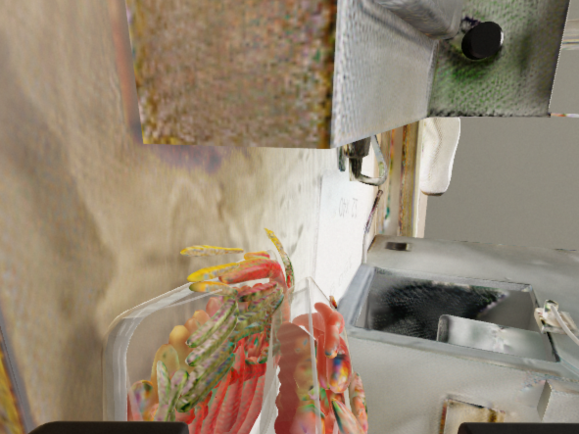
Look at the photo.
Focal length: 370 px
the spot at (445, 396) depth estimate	381 mm
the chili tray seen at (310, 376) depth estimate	116 mm
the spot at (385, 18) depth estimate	126 mm
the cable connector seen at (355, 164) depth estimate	261 mm
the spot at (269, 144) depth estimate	111 mm
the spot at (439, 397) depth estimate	384 mm
